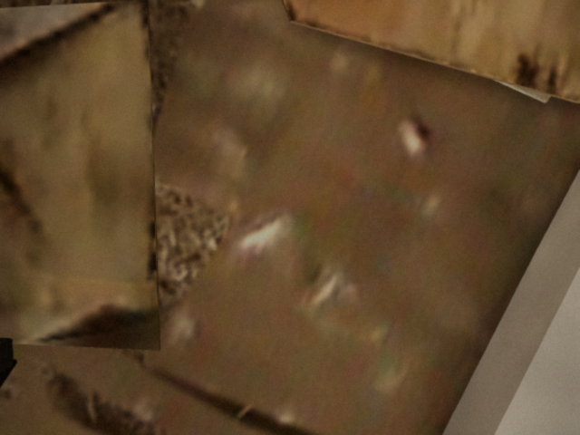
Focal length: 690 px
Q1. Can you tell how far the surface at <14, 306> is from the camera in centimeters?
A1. 15.4

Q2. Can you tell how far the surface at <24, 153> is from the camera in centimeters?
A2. 15.2

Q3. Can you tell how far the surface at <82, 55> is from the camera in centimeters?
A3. 15.2

